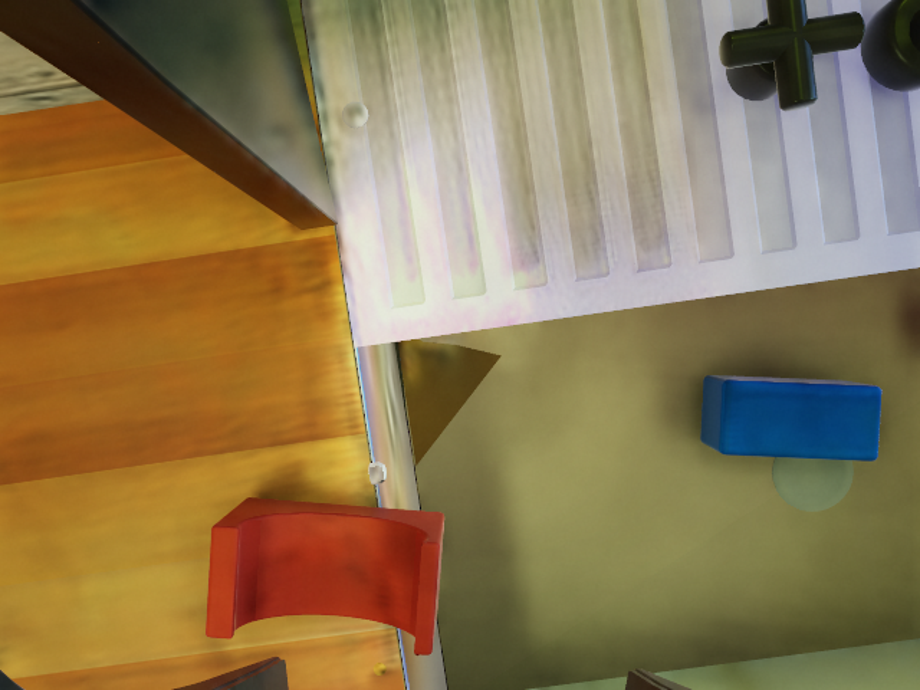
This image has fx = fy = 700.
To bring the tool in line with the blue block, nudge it right.
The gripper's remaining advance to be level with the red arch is 4.8 cm.
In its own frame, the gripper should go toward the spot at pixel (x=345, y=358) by 3.4 cm left and 4.0 cm up.
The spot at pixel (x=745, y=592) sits 19.5 cm from the gripper's fingertips.
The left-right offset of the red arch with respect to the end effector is 3.9 cm left.
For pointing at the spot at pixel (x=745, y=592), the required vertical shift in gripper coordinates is down.
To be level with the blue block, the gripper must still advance 12.2 cm.
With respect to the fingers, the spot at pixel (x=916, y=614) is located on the right.
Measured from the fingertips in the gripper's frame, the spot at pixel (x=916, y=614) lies 19.5 cm right, 10.0 cm down and 11.7 cm forward.
